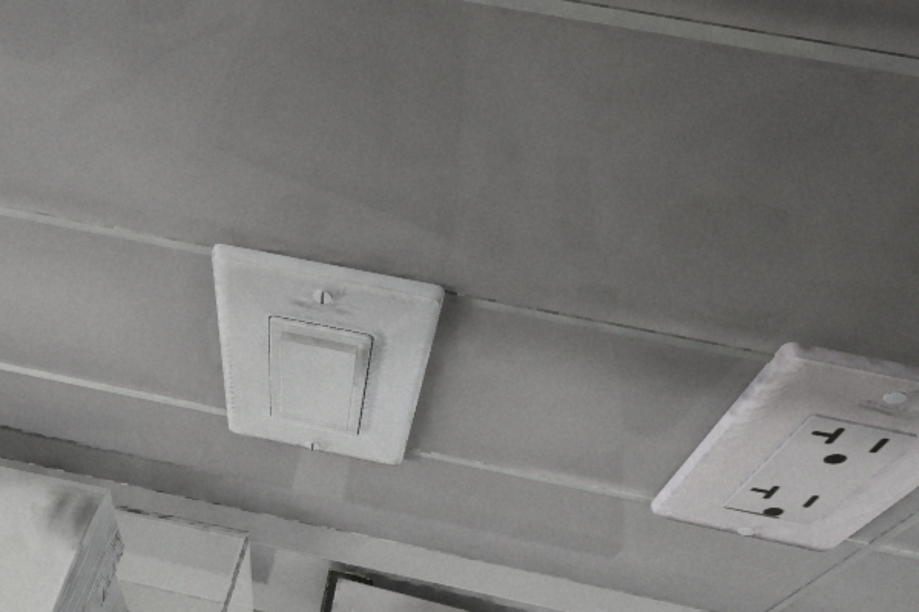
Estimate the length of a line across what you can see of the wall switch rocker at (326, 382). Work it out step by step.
Actual span: about 2.5 cm
Endpoints: (281, 376), (352, 386)
Span in the image = sqrt((352 - 281)^2 + (386 - 376)^2) = 72 px
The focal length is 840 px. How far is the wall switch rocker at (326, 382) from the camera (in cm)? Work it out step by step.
Depth = focal length * actual span / span in the image = 840 * 2.5 / 72 = 29.2 cm
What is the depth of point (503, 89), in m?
0.19
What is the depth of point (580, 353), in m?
0.26
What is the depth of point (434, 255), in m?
0.24
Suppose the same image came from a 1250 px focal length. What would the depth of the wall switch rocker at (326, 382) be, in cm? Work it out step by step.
Depth = focal length * actual span / span in the image = 1250 * 2.5 / 72 = 43.4 cm
